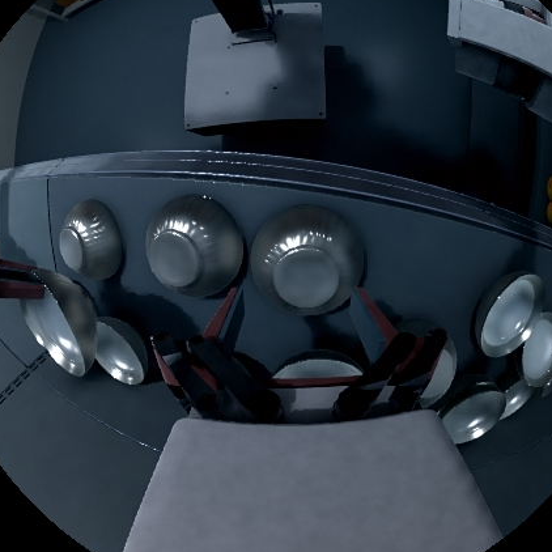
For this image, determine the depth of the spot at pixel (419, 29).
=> 71.0 cm
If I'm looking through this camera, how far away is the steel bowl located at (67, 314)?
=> 15.3 cm
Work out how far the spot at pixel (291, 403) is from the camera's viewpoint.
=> 7.6 cm
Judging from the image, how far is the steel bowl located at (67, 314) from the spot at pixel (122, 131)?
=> 165.3 cm
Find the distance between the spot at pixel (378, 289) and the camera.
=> 25.6 cm
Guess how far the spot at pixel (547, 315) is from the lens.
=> 20.5 cm
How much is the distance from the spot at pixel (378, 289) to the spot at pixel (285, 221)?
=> 12.9 cm
